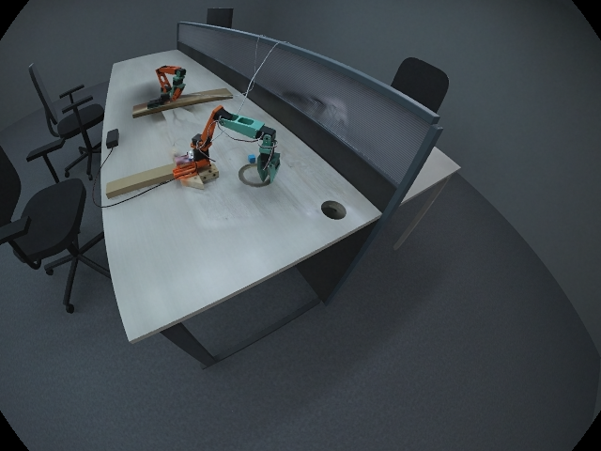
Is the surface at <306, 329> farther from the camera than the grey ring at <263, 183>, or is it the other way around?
the surface at <306, 329>

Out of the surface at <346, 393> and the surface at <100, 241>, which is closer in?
the surface at <346, 393>

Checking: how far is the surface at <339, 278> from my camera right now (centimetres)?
106.2 centimeters

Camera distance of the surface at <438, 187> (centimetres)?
117.8 centimeters

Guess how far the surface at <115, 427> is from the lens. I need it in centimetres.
61.0 centimeters

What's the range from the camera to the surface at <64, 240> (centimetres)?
69.2 centimeters

